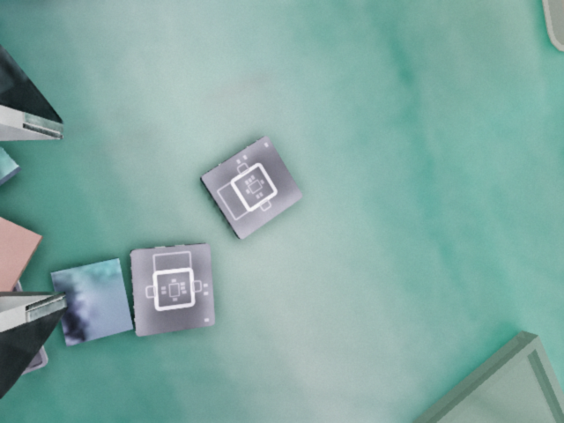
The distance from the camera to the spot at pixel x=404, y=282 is 0.27 m.
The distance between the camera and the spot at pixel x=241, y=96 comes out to 0.24 m.
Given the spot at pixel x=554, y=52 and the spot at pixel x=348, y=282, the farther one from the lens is the spot at pixel x=554, y=52.
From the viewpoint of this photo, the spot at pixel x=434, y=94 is 0.28 m away.
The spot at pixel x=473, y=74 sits 0.29 m from the camera.
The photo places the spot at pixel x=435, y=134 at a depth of 0.28 m.
